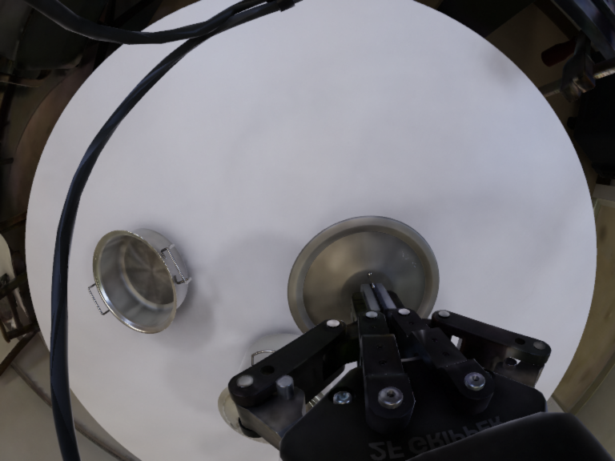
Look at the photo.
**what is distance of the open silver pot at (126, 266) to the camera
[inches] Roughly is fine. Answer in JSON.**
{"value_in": 9}

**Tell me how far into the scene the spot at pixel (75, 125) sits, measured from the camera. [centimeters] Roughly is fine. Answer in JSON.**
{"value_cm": 20}

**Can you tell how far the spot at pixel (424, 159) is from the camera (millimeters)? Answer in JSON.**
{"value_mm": 201}

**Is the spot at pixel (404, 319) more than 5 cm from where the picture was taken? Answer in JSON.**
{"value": true}

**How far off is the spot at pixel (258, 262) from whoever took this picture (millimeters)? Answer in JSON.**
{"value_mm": 227}

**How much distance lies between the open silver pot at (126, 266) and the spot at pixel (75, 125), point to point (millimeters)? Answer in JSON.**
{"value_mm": 174}

